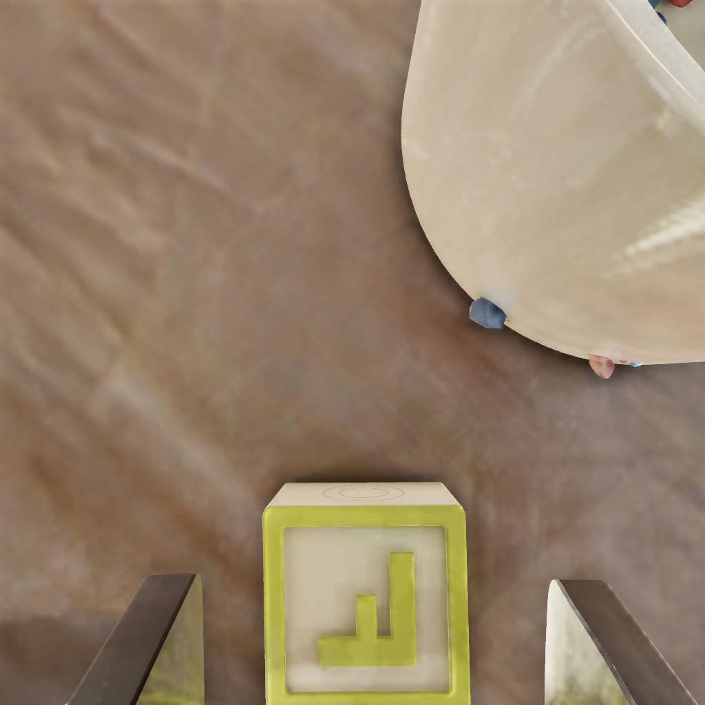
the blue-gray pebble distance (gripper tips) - 2.2 in
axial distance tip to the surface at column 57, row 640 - 1.6 in
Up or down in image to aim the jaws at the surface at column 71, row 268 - up
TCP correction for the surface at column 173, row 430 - left 1.4 in and up 0.7 in
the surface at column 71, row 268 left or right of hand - left
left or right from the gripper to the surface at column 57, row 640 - left
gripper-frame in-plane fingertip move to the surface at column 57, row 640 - left 2.2 in and down 0.7 in
